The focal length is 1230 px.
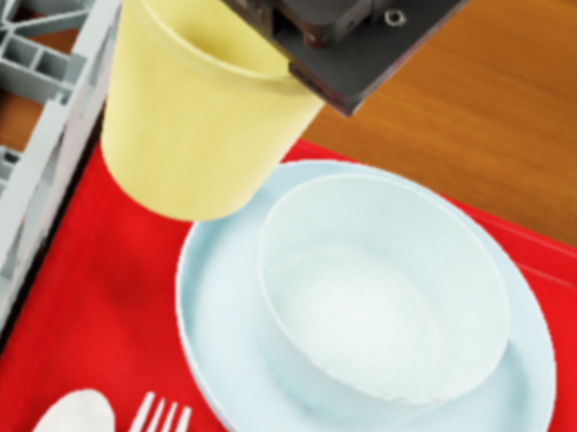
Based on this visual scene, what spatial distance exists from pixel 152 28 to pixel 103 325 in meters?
0.227

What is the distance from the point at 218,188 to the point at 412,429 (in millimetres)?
216

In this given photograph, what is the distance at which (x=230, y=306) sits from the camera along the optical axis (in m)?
0.569

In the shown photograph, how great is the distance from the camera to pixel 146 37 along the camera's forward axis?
0.350m

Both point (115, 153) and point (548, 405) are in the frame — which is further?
point (548, 405)

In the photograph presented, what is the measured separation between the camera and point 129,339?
544mm

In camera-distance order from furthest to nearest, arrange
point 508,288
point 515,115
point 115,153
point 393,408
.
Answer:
point 515,115 > point 508,288 > point 393,408 > point 115,153

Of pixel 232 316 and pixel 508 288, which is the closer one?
pixel 232 316

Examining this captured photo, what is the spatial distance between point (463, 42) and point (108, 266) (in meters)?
0.298

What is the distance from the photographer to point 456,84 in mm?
728

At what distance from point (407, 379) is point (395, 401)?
0.219 ft

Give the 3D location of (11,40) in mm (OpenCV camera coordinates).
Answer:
(-140, -88, 608)

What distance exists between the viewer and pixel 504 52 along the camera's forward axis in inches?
29.95

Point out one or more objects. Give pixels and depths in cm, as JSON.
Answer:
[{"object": "white spoon", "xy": [89, 431], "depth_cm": 50.4}, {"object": "light blue bowl", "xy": [362, 262], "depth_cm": 60.6}]

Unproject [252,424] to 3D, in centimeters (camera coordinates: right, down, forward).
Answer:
(-1.6, 9.1, 53.6)

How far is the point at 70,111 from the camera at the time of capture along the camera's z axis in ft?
1.586

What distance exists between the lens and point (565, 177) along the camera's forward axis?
0.711 meters

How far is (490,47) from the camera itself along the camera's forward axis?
2.491 feet
